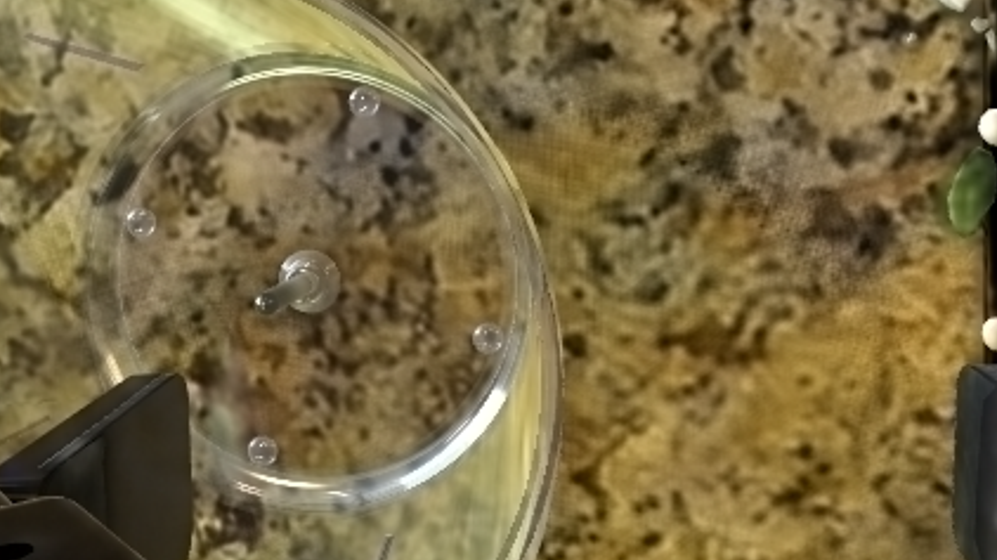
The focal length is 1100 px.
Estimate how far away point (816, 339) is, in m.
0.252
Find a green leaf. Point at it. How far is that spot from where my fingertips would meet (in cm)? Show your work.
Where the fingertips would meet: pixel (569, 419), depth: about 13.7 cm
Green leaf: pixel (962, 197), depth: about 24.3 cm
Ahead = object depth - fingertip depth = 24.3 - 13.7 = 10.6 cm
Right of the fingertips: about 9.0 cm
Down from the fingertips: about -2.7 cm
Distance = sqrt(ahead^2 + right^2 + down^2) = sqrt(10.6^2 + 9.0^2 + (-2.7)^2) = 14.2 cm
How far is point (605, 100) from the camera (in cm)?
25.2
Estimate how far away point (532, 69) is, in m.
0.253
